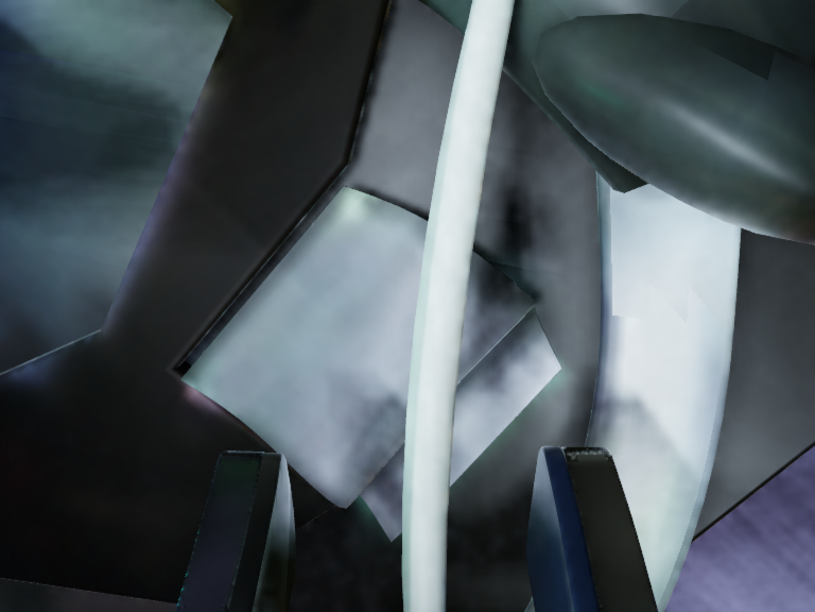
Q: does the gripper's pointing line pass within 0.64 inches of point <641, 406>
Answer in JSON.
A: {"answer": false}
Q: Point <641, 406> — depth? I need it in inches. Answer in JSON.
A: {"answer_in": 4.5}
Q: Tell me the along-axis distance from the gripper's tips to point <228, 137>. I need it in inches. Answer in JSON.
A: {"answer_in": 1.6}
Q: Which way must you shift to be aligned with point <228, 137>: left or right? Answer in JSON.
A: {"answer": "left"}
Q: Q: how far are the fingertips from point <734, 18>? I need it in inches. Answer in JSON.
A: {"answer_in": 2.3}
